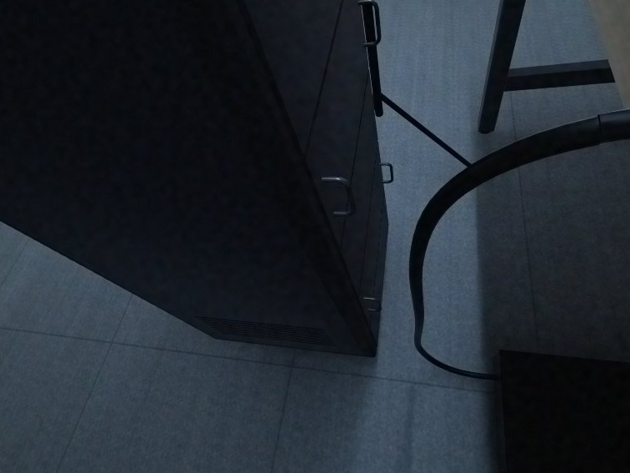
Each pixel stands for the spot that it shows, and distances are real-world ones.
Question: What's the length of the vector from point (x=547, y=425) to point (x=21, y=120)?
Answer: ~913 mm

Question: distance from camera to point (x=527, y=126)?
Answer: ~1160 mm

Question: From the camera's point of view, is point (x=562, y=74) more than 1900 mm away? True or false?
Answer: false

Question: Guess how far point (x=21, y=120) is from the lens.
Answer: ~289 mm

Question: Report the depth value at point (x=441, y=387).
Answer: ~836 mm

